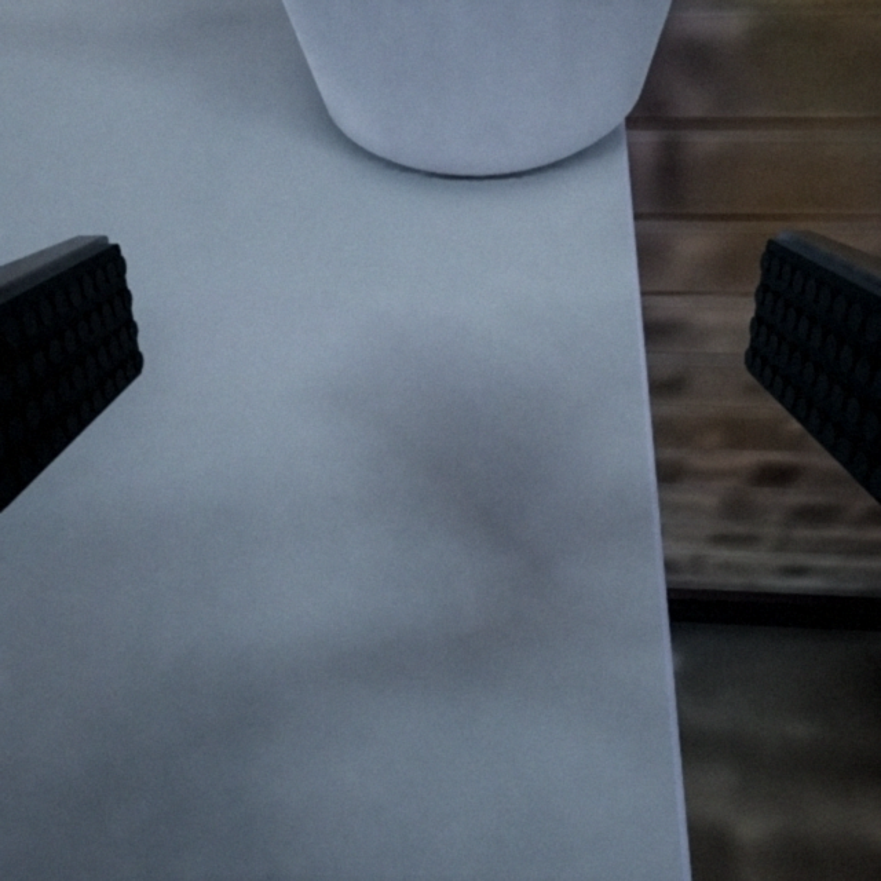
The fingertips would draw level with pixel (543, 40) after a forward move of four centimetres.
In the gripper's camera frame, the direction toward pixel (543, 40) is up.
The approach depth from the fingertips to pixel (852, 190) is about twenty-nine centimetres.
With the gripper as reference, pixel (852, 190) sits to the right.
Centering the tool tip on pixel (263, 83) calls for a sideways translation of five centimetres left.
